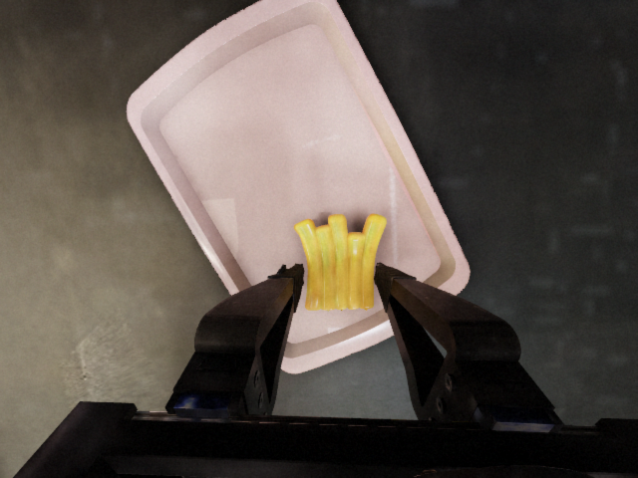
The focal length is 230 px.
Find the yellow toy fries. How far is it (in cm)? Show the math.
Pixel: (329, 245)
Opposite edges: (340, 214), (342, 310)
Apparent size = sqrt((342 - 340)^2 + (310 - 214)^2) = 96 px
Physical size: about 5.8 cm
Depth = focal length * physical size / apparent size = 230 * 5.8 / 96 = 13.9 cm
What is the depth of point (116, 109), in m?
0.158
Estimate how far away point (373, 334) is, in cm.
15.8
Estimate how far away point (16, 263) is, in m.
0.172
